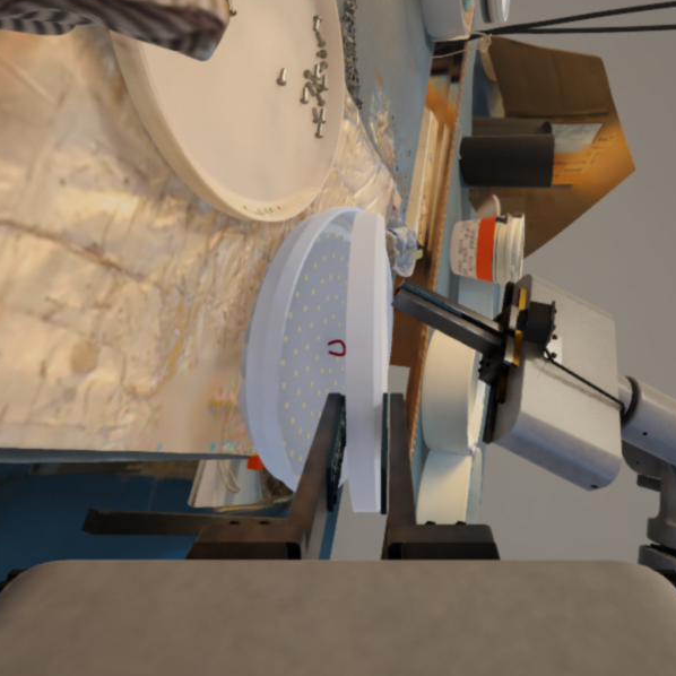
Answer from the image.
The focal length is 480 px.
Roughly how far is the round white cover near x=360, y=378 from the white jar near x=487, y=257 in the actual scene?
57.1 centimetres

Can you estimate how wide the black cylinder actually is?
8.6 centimetres

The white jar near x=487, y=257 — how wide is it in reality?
9.4 centimetres

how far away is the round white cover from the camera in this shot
20.4 centimetres

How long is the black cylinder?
15.0 centimetres

